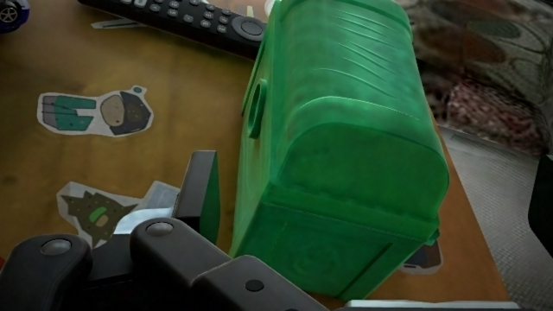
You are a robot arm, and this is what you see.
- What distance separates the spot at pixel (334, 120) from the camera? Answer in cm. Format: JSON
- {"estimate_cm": 22.2}
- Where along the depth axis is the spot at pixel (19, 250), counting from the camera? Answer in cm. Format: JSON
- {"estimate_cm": 10.6}
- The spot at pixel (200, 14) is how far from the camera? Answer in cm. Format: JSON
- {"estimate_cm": 39.1}
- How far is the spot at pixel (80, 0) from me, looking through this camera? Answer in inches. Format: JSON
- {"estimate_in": 14.6}
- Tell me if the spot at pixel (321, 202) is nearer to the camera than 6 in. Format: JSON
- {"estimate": false}
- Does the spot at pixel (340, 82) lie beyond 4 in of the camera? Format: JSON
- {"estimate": true}
